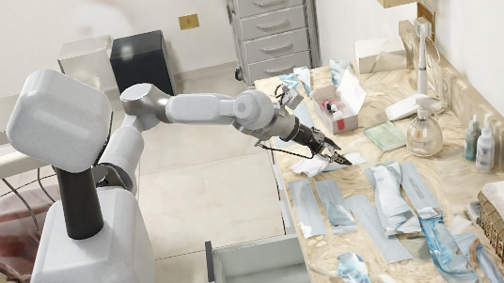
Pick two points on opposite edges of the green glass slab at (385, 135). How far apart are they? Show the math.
Real size ≈ 8.6 cm
Edge pixels: (370, 140), (401, 131)
Size in the image = √((401 − 370)² + (140 − 131)²) = 32 px
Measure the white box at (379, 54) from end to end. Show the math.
Real size ≈ 15.4 cm
Edge pixels: (356, 57), (406, 51)
Size in the image = √((406 − 356)² + (57 − 51)²) = 50 px
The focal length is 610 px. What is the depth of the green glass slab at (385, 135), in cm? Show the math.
Depth = focal length × real size / size in the image = 610 × 8.6 / 32 = 163.9 cm
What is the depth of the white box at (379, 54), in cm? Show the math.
Depth = focal length × real size / size in the image = 610 × 15.4 / 50 = 187.9 cm
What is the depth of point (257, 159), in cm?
344.9
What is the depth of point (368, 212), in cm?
141.8
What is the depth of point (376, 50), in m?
1.980
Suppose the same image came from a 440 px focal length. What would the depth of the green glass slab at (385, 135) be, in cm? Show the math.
Depth = focal length × real size / size in the image = 440 × 8.6 / 32 = 118.2 cm
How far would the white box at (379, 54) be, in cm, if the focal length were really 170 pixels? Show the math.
Depth = focal length × real size / size in the image = 170 × 15.4 / 50 = 52.4 cm
